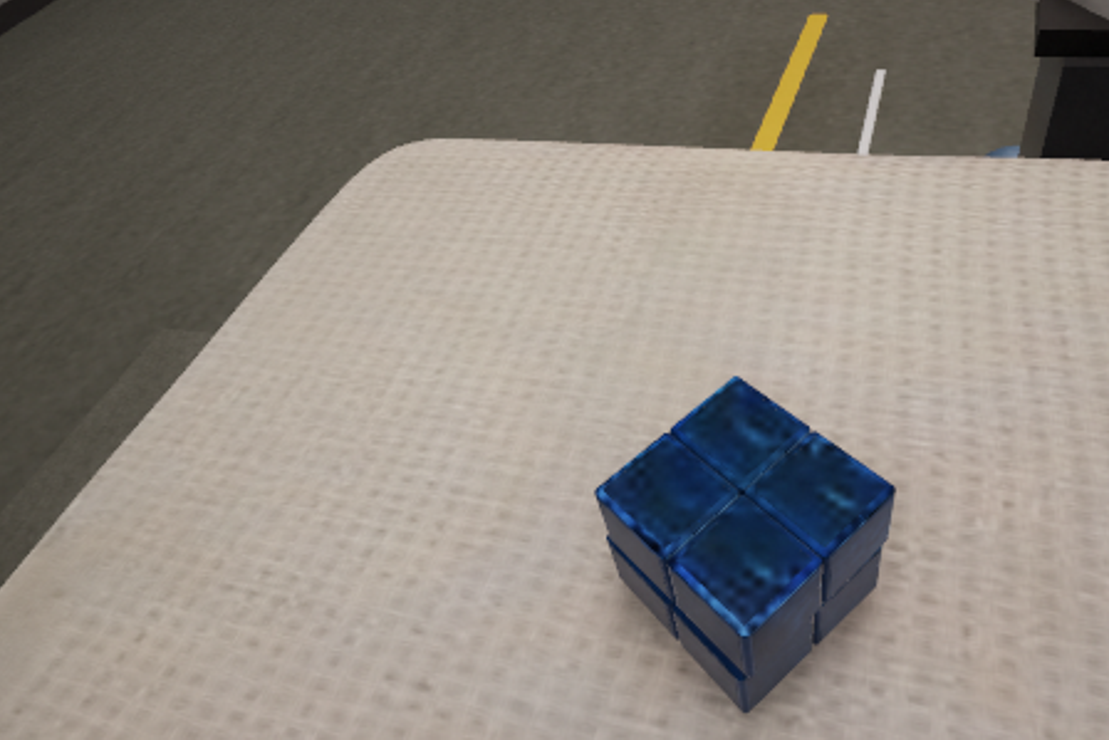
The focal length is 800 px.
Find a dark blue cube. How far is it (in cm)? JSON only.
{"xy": [726, 577], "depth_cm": 20.7}
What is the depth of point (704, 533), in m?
0.217
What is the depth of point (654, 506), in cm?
22.5
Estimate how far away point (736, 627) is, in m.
0.198
